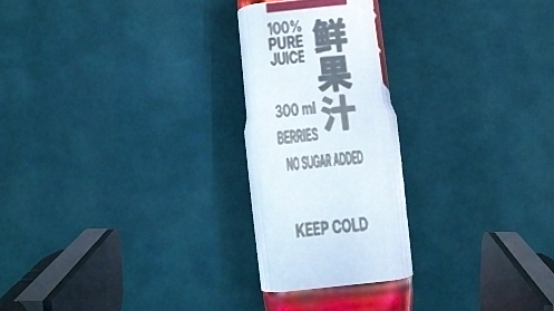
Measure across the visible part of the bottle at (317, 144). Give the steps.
Physical span ≈ 5.8 cm
Endpoints: (246, 152), (399, 136)
Span in the image = √((399 - 246)² + (152 - 136)²) = 154 px
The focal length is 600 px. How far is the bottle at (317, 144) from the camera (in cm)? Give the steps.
Depth = focal length · physical span / span in the image = 600 · 5.8 / 154 = 22.6 cm
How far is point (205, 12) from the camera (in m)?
0.289
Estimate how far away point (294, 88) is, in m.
0.225
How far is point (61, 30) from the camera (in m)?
0.289
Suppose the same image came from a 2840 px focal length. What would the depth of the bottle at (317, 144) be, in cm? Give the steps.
Depth = focal length · physical span / span in the image = 2840 · 5.8 / 154 = 107.0 cm
